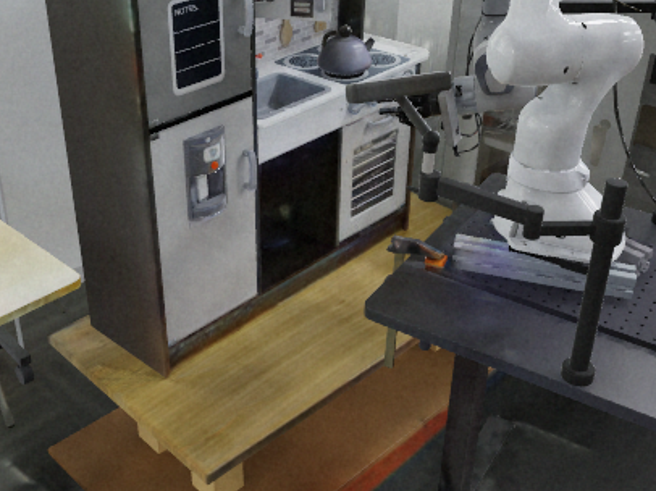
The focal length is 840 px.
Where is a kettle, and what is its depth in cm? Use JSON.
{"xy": [351, 58], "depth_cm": 201.3}
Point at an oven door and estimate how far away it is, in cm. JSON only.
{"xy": [374, 144], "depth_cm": 217.6}
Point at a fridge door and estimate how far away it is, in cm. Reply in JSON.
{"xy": [207, 55], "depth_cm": 164.4}
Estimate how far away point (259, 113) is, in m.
2.046
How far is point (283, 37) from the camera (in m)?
2.177
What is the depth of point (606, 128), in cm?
217.6
